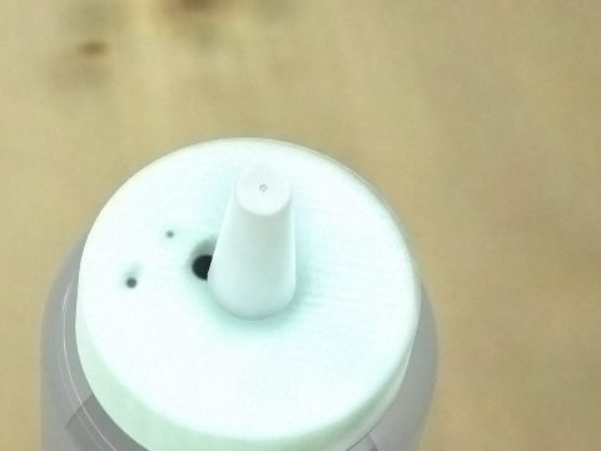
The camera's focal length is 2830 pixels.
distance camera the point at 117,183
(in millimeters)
506

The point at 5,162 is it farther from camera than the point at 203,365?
Yes

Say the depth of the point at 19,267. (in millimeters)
497

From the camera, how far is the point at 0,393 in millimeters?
485

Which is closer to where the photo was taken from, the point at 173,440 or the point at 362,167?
point at 173,440

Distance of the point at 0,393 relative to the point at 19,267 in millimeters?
25

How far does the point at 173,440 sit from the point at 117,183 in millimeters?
187

